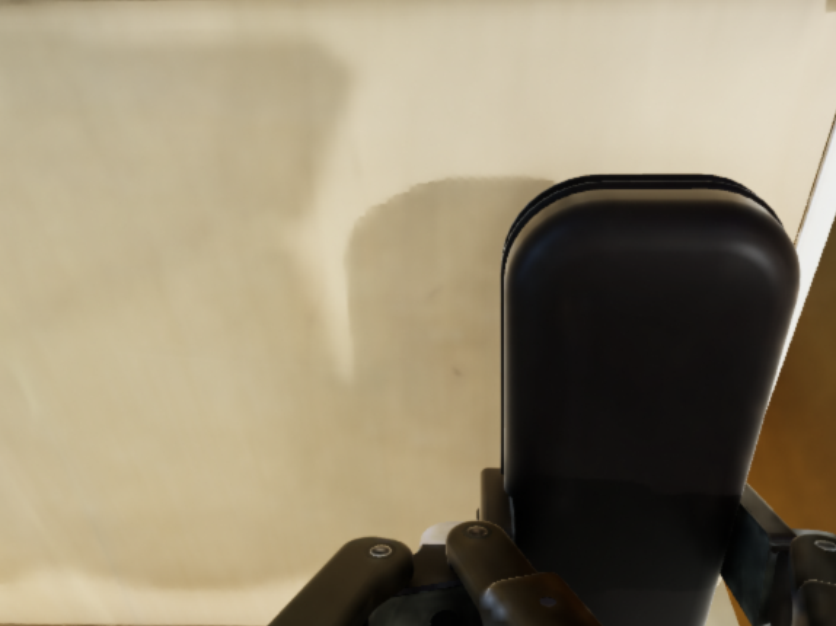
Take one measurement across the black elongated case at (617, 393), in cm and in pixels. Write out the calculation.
Real size ~ 5.4 cm
Edges: (501, 360), (758, 433)
Apparent size = sqrt((758 - 501)**2 + (433 - 360)**2) = 267 px
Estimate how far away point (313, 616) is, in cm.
9.6
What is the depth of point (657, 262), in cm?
11.0
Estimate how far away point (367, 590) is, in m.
0.104
